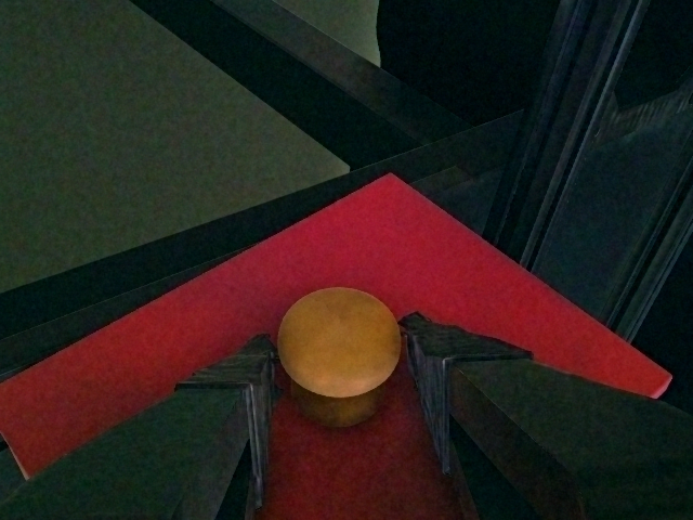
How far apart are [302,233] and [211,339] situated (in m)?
0.039

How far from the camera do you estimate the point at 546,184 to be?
27.1 cm

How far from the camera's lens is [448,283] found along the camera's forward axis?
0.181 metres

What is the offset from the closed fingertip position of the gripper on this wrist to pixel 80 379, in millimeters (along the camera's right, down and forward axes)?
(-53, 8, 6)

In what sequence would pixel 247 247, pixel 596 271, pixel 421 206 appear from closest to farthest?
pixel 421 206 < pixel 247 247 < pixel 596 271

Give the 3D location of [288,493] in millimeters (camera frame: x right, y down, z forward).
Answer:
(-11, 43, 142)

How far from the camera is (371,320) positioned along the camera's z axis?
0.472ft

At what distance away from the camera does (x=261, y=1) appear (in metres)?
0.600

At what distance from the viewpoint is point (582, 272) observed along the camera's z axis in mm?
412

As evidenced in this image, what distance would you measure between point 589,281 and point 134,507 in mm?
383

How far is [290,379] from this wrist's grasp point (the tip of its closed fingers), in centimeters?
1.5

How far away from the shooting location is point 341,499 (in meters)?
0.141

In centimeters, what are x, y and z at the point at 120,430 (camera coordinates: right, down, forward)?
(-3.0, 2.3, 10.4)

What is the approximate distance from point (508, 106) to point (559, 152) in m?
0.266

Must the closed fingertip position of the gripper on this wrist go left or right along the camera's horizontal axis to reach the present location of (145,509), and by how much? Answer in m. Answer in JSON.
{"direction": "left", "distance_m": 0.019}

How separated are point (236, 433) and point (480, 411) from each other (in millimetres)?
36

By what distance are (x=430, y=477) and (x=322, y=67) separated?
1.377ft

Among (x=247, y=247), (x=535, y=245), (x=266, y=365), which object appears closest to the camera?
(x=266, y=365)

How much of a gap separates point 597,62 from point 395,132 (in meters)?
0.246

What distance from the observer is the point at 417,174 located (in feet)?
0.883

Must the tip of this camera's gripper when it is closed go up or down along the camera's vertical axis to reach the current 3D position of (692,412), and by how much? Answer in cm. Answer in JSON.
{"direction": "down", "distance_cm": 8.4}

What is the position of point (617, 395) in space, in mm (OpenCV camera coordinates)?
(36, 18, 101)

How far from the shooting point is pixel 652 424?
0.296ft

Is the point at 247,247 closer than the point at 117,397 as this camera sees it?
No

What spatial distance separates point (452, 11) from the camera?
1.721 feet

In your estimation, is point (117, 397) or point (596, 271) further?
point (596, 271)

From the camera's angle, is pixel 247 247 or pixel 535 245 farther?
pixel 535 245
